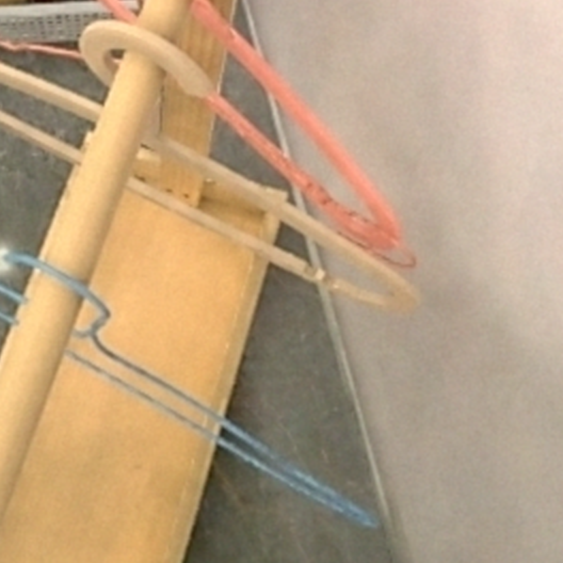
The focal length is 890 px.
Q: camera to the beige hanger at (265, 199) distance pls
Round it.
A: 55 cm
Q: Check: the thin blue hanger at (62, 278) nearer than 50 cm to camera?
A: yes
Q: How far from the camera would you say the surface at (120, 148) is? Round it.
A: 43 cm
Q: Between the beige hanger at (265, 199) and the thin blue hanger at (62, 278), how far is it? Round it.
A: 18 cm
